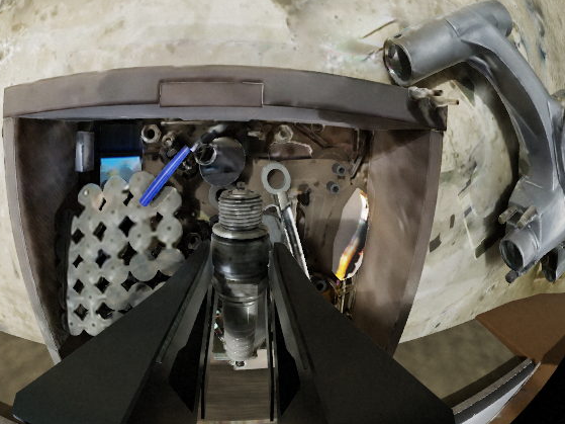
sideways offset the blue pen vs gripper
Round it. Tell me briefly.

6 centimeters left or so.

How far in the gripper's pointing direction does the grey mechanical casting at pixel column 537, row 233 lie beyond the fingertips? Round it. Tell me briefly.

Roughly 7 centimeters ahead of the tips.

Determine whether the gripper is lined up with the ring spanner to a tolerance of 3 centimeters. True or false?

False.

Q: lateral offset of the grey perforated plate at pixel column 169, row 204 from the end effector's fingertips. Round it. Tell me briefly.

It's 6 centimeters left.

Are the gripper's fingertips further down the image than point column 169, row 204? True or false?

True.

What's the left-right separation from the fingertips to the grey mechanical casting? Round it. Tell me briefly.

Roughly 37 centimeters right for the grey mechanical casting.

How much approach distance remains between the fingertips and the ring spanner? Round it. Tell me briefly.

11 centimeters along the approach axis.

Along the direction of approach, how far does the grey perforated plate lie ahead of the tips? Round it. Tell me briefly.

About 9 centimeters, forward only.

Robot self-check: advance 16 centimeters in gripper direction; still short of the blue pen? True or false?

False.

